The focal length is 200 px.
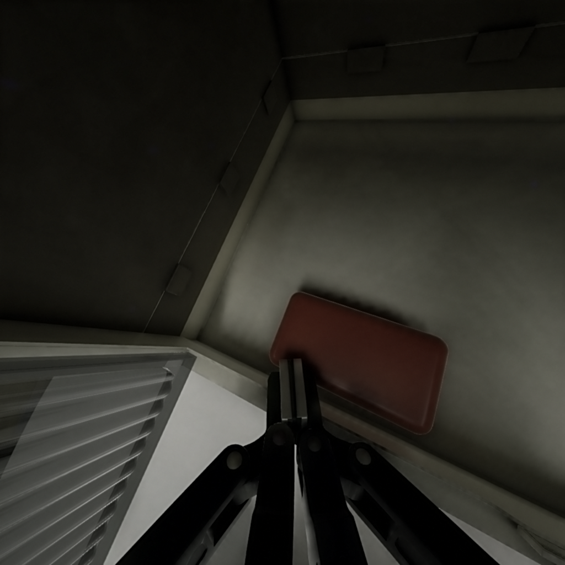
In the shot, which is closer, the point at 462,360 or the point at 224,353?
the point at 462,360

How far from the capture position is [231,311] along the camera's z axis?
0.193 metres

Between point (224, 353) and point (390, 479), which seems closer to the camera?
point (390, 479)

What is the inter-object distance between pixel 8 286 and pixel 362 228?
21.5 centimetres

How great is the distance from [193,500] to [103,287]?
0.353 feet

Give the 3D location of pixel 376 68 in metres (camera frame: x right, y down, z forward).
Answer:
(0.082, -0.186, 0.176)

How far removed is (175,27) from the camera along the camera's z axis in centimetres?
10.9

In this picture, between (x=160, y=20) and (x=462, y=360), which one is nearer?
(x=160, y=20)

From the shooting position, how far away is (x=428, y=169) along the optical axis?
184 mm

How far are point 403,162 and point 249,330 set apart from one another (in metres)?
0.214

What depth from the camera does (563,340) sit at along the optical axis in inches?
4.99

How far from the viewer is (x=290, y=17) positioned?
0.168 metres

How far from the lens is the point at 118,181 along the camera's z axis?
0.343 ft

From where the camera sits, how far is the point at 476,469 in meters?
0.120

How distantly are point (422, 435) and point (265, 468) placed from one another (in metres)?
0.116

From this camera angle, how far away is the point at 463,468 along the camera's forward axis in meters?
0.120

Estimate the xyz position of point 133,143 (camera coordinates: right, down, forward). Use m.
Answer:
(-0.078, -0.072, 0.106)
